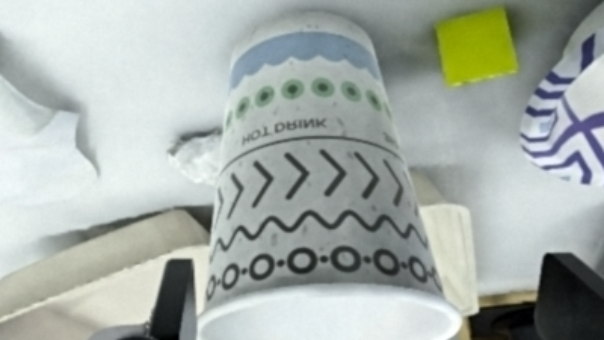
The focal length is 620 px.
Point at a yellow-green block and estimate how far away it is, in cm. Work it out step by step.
Position in the image: (489, 38)
Edges: (441, 55), (511, 38)
Apparent span = √((511 - 441)² + (55 - 38)²) = 72 px
Physical span ≈ 2.6 cm
Distance from the camera = focal length × physical span / apparent span = 620 × 2.6 / 72 = 22.4 cm
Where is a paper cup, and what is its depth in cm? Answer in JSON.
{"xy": [284, 262], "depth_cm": 17.9}
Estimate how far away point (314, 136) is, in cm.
20.3
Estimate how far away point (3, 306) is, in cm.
38.1
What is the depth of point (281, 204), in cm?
19.1
